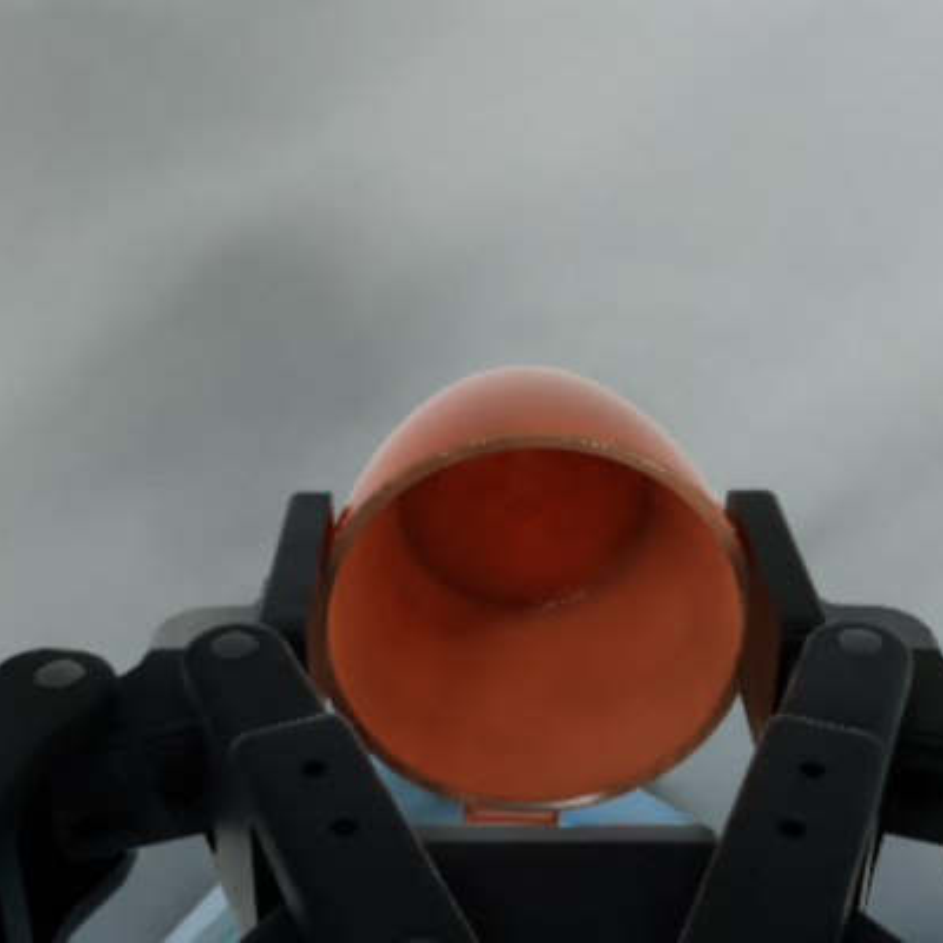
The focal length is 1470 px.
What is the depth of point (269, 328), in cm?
32.0
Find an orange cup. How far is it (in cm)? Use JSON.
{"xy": [472, 628], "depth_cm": 23.3}
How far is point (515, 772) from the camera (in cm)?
21.1
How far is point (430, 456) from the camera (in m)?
0.18
